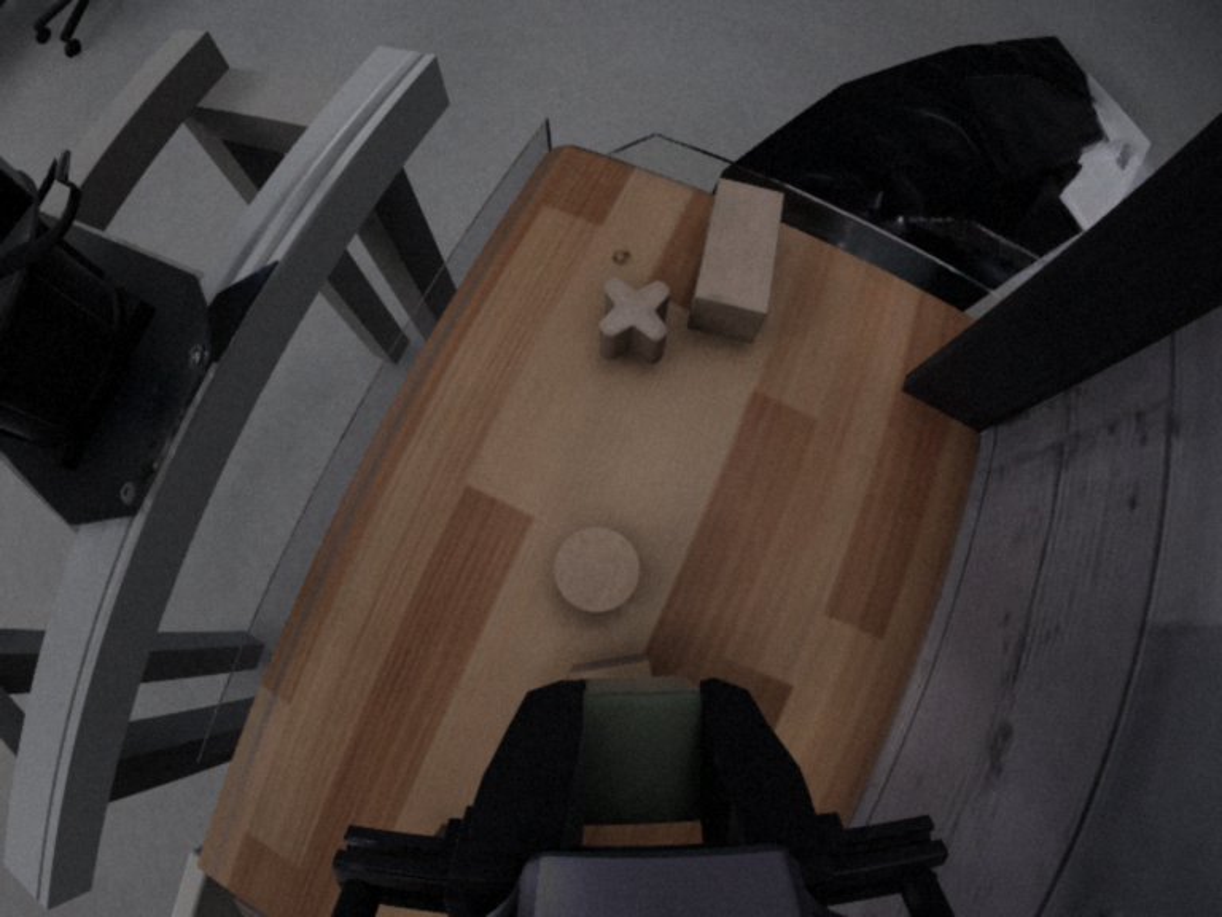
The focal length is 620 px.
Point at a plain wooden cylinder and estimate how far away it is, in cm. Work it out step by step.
Position in the image: (607, 572)
Opposite edges: (567, 539), (627, 600)
Span in pixels = √((627 − 567)² + (600 − 539)²) = 86 px
True span ≈ 2.8 cm
Depth = focal length × true span / span in pixels = 620 × 2.8 / 86 = 20.2 cm
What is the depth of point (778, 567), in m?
0.231
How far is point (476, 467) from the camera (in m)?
0.240
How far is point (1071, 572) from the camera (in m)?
0.147
